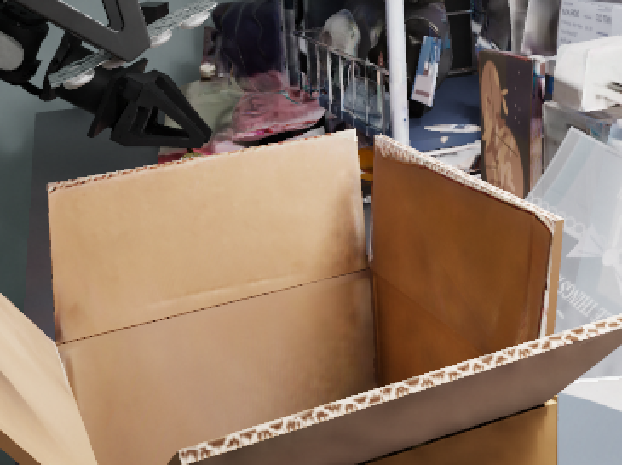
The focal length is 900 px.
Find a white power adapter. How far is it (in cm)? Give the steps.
Pixel: (583, 74)
Edge pixels: (601, 39), (601, 109)
Size in the image = 109 - 39 = 70 px
Physical size: about 4.7 cm
Depth = focal length * physical size / size in the image = 900 * 4.7 / 70 = 60.4 cm
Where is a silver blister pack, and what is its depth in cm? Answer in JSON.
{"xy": [157, 29], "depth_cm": 43.3}
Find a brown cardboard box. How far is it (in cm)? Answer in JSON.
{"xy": [261, 404], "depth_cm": 42.0}
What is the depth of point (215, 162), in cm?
40.0
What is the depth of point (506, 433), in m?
0.295
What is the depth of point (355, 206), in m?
0.423
